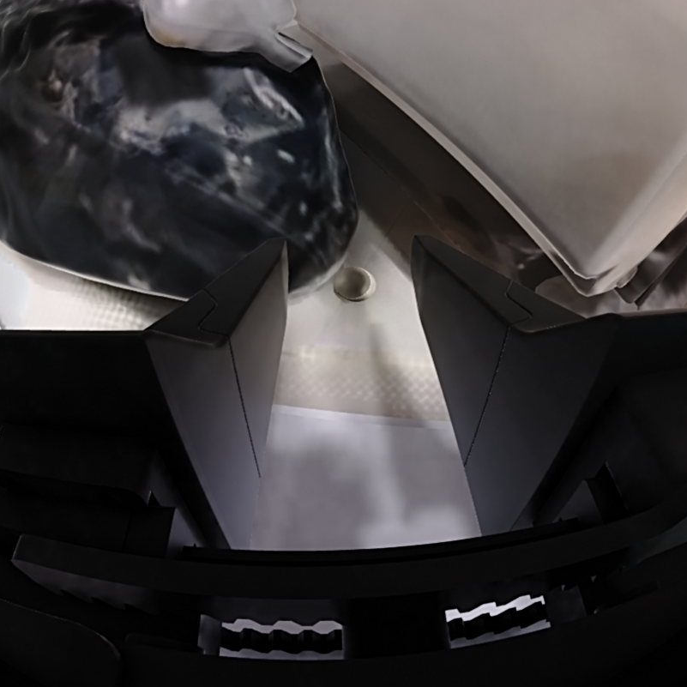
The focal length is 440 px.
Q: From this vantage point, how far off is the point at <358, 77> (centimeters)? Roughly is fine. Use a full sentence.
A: In this image, the depth of the point at <358, 77> is roughly 21 centimetres.
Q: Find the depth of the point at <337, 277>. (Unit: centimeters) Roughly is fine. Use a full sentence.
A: The point at <337, 277> is at a depth of 16 centimetres.
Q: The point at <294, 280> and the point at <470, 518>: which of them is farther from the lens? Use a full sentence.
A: Comparing how far the point at <294, 280> and the point at <470, 518> are from the camera, the farther is the point at <294, 280>.
